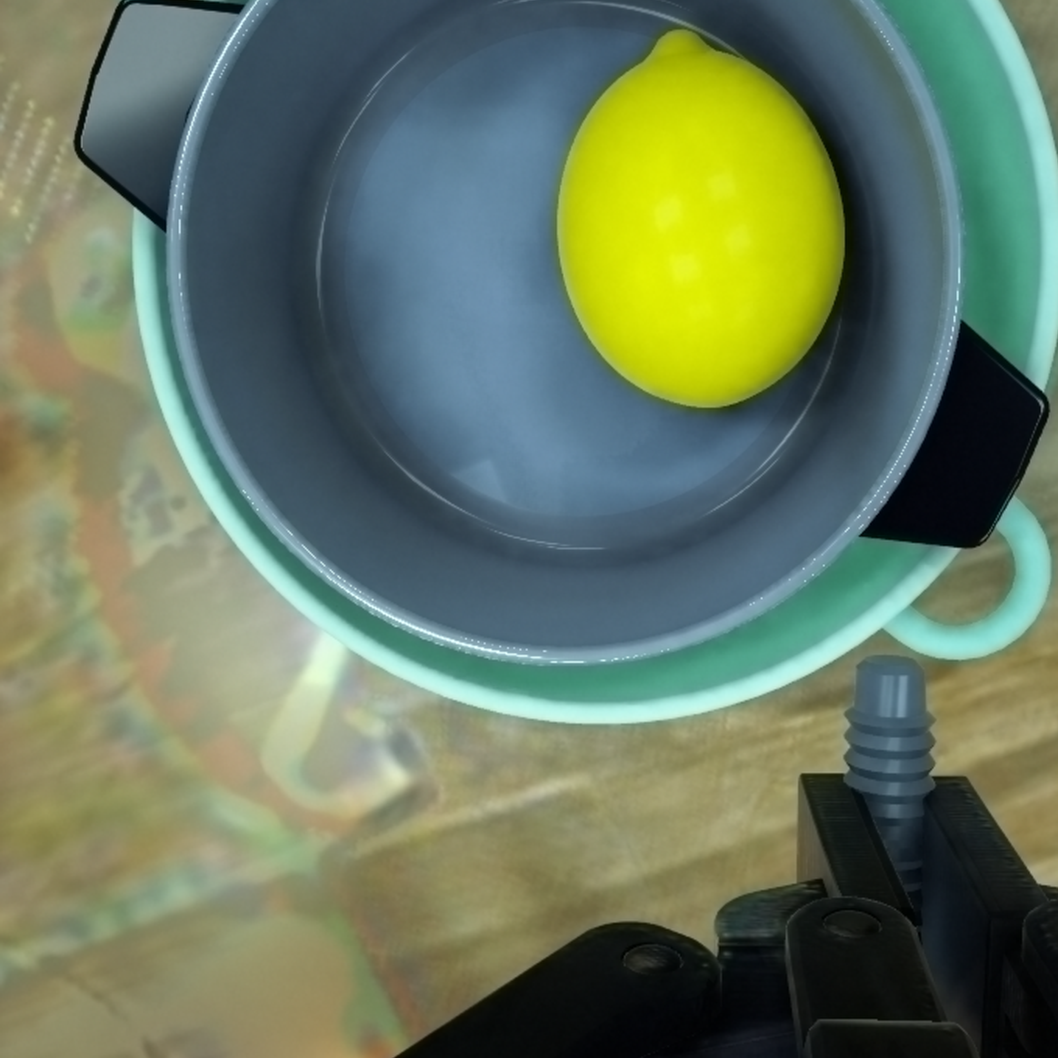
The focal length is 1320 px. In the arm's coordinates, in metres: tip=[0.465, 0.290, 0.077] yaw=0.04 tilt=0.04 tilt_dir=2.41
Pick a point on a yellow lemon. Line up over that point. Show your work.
Yellow lemon: pixel (682, 139)
Where the gripper would land: (793, 616)
Gap right in the picture ≈ -0.023 m
Gap up in the picture ≈ 0.093 m
Picture right, in the arm's axes = (cos(yaw), sin(yaw)) = (cos(0.04), sin(0.04)) = (0.999, 0.040)
Picture up, in the arm's axes = (-sin(yaw), cos(yaw)) = (-0.040, 0.999)
Move = gap right * picture right + gap up * picture up = -0.023 * (0.999, 0.040) + 0.093 * (-0.040, 0.999) = (-0.027, 0.092) m
New position = tip + move = (0.465, 0.290) + (-0.027, 0.092) = (0.438, 0.382) m
Length of the move = sqrt((-0.027)^2 + 0.092^2) = 0.096 m
Lined up to begin with (within 0.02 m)? 0.096 >= 0.02, so no
